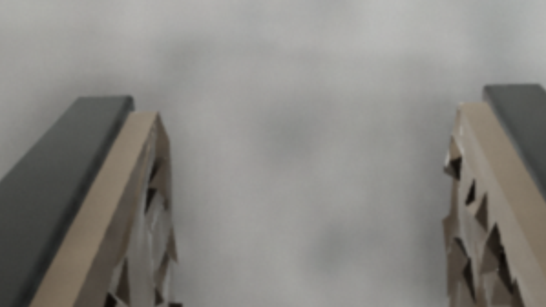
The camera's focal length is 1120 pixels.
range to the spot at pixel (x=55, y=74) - 0.085 m
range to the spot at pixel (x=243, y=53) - 0.085 m
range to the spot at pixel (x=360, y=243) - 0.089 m
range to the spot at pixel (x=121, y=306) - 0.055 m
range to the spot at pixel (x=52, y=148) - 0.069 m
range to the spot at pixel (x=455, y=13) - 0.083 m
